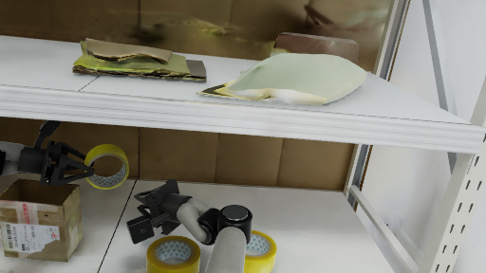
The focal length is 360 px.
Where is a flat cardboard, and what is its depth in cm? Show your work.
Position in the image: (158, 55)
Edges: (86, 48), (169, 59)
Size in the image = sqrt((169 - 86)^2 + (59 - 48)^2) = 84 px
Real size ≈ 16.5 cm
Distance from the camera = focal length * real size / size in the image = 360 * 16.5 / 84 = 70.7 cm
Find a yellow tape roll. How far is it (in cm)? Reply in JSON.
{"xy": [94, 155], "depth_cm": 80.0}
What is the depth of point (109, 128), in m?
1.140
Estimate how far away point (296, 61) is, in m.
0.719
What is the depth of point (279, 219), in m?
1.068
